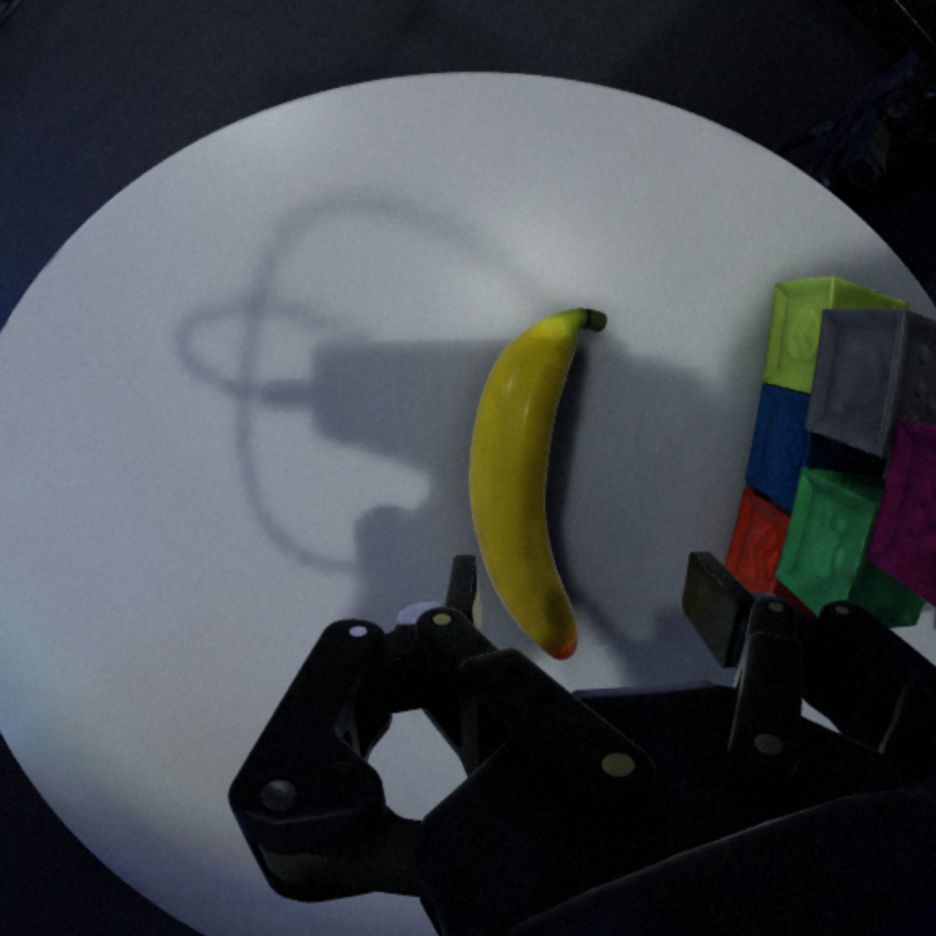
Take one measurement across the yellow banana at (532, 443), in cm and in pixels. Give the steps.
True span ≈ 14.4 cm
Edge pixels: (517, 623), (544, 319)
Apparent span = √((544 - 517)² + (623 - 319)²) = 305 px
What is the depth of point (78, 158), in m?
0.843
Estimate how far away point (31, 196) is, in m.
0.859
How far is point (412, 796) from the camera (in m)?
0.327
